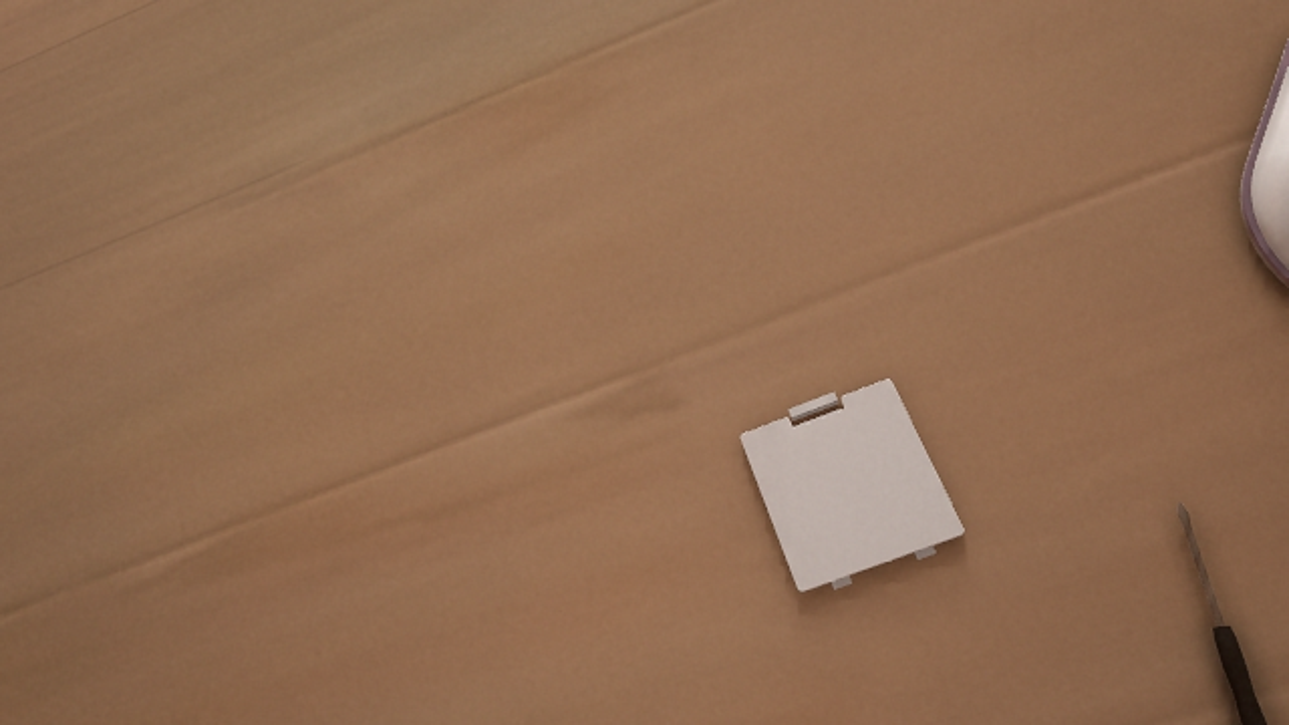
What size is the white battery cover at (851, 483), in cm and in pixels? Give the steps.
True span: about 6.2 cm
Endpoints: (819, 399), (882, 563)
Span in the image = sqrt((882 - 819)^2 + (563 - 399)^2) = 176 px
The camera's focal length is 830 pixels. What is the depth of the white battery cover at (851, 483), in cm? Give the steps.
Depth = focal length * true span / span in the image = 830 * 6.2 / 176 = 29.2 cm
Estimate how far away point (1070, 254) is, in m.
0.31
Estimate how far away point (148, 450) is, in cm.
37.9
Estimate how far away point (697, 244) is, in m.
0.35
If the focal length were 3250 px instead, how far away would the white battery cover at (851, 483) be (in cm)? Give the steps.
Depth = focal length * true span / span in the image = 3250 * 6.2 / 176 = 114.5 cm
